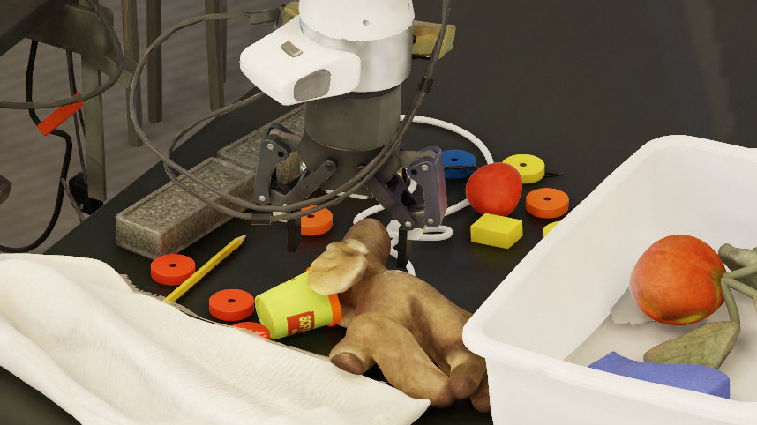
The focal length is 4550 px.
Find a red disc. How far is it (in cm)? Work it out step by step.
Position in the image: (225, 302)
Edge pixels: (209, 305), (253, 305)
Apparent size = 253 - 209 = 44 px
Actual size ~ 3.5 cm
Distance = focal length * actual size / apparent size = 4550 * 3.5 / 44 = 361.9 cm
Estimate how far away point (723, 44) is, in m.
4.023
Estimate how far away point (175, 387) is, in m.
3.460
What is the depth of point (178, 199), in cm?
372.1
